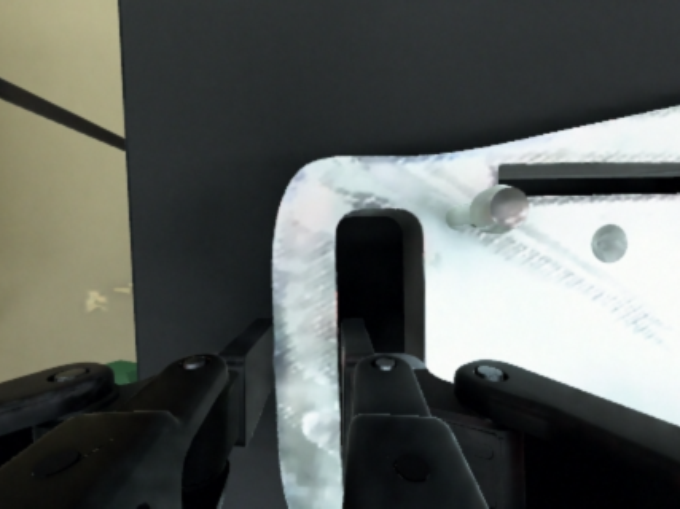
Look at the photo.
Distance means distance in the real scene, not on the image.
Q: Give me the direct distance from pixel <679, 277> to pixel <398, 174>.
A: That's roughly 102 millimeters.
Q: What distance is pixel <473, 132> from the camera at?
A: Close to 126 millimeters.
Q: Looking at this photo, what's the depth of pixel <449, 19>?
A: The depth is 125 millimeters.
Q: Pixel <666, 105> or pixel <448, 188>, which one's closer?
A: The nearer one is pixel <448, 188>.
